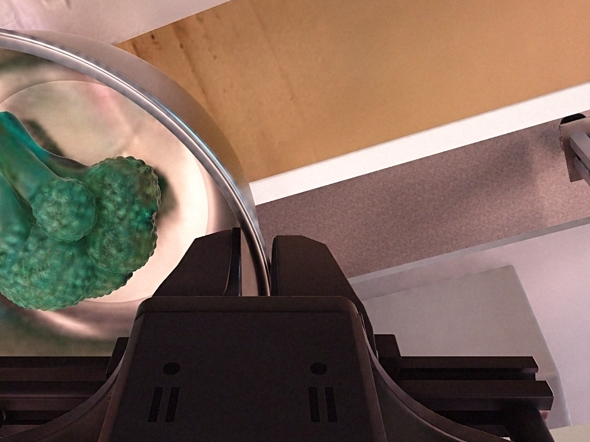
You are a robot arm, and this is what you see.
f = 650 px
> how far r the fingers from the green toy broccoli
Roughly is fine.
6 centimetres.
